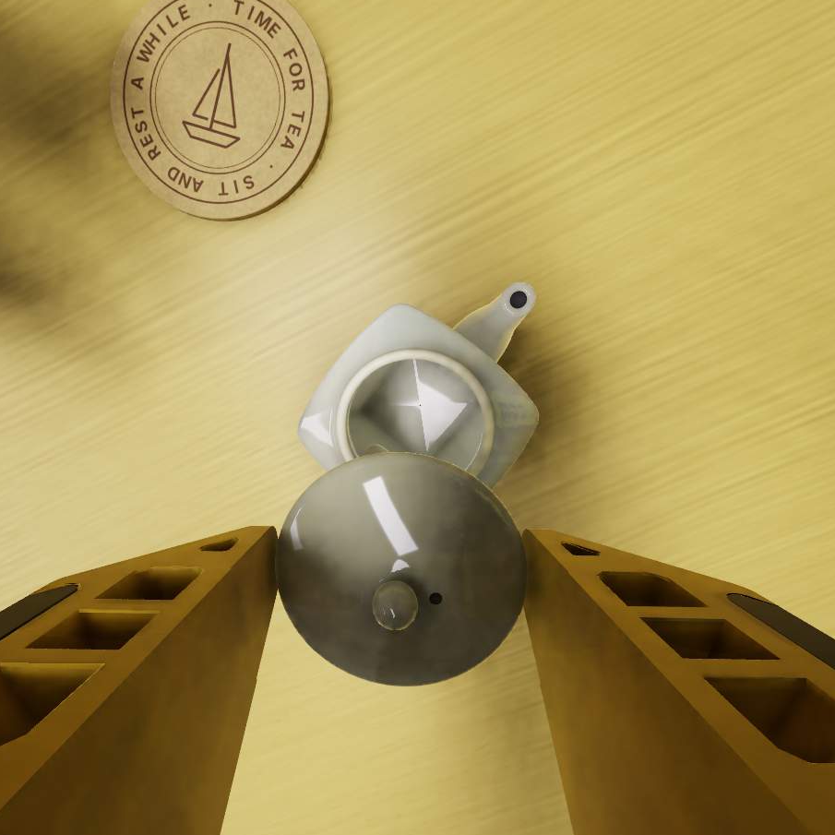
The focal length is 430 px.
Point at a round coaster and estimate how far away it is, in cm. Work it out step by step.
Pixel: (203, 90)
Endpoints: (109, 96), (330, 96)
Size in the image = 330 - 109 = 221 px
Physical size: about 9.6 cm
Depth = focal length * physical size / size in the image = 430 * 9.6 / 221 = 18.7 cm
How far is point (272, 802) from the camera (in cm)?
22.6
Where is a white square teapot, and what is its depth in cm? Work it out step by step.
Pixel: (483, 403)
Endpoints: (315, 391), (519, 386)
Size in the image = sqrt((519 - 315)^2 + (391 - 386)^2) = 204 px
Physical size: about 6.2 cm
Depth = focal length * physical size / size in the image = 430 * 6.2 / 204 = 13.1 cm
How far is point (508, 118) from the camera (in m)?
0.18
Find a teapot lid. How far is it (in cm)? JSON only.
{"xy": [406, 601], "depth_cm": 7.6}
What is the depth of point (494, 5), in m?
0.17
